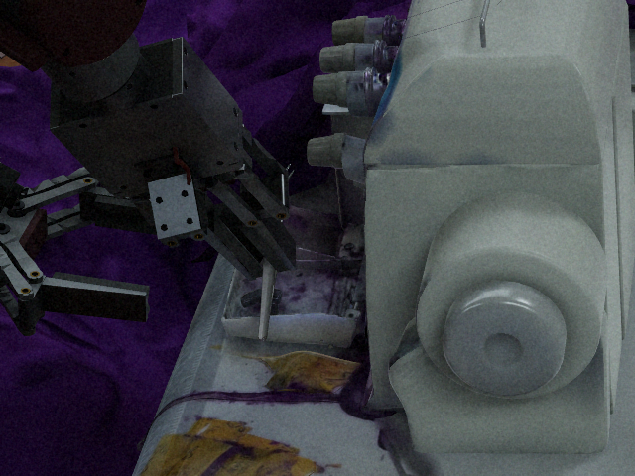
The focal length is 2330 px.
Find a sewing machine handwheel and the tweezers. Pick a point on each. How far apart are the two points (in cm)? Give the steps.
Sewing machine handwheel: pixel (520, 329), depth ≈ 124.2 cm
Tweezers: pixel (268, 287), depth ≈ 143.5 cm
Offset across the image ≈ 14.5 cm
Depth offset = 143.5 - 124.2 = 19.3 cm
Distance = √(offset across the image² + depth offset²) = √(14.5² + 19.3²) = 24.1 cm
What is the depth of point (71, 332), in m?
2.406
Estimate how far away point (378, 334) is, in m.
1.350
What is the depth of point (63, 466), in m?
2.282
